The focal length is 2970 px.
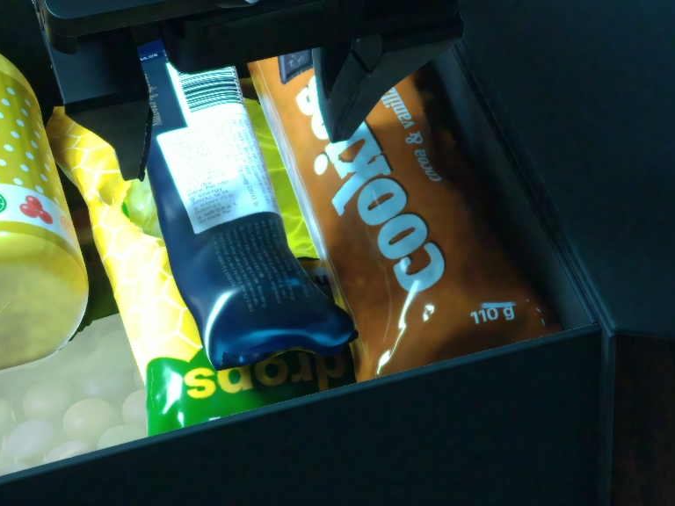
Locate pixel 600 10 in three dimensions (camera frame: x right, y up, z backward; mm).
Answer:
(75, 69, -846)

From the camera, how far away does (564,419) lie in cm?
75.1

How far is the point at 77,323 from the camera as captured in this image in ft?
2.656

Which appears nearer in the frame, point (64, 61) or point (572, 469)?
point (64, 61)

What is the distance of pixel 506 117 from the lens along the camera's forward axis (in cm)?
78.2

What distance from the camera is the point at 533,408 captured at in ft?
2.441

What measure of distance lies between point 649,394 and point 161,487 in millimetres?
163

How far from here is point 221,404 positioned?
76.6cm

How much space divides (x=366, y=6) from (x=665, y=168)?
127mm

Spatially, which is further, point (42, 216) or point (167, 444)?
point (42, 216)

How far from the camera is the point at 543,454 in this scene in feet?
2.486

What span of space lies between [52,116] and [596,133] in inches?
6.58

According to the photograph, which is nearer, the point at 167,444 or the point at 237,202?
the point at 167,444

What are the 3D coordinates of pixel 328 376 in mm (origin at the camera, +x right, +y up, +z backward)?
(-2, -32, -775)

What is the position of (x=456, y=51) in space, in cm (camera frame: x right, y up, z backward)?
(3.2, 5.5, -80.5)

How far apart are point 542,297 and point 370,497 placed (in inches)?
2.70

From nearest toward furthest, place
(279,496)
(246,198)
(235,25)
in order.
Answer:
1. (235,25)
2. (279,496)
3. (246,198)

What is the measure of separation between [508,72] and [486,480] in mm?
115

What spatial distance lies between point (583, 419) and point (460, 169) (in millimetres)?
84

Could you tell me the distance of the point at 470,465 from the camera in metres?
0.753

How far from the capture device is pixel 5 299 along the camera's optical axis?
2.601ft

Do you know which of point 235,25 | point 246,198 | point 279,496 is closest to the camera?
point 235,25

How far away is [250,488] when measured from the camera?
28.91 inches
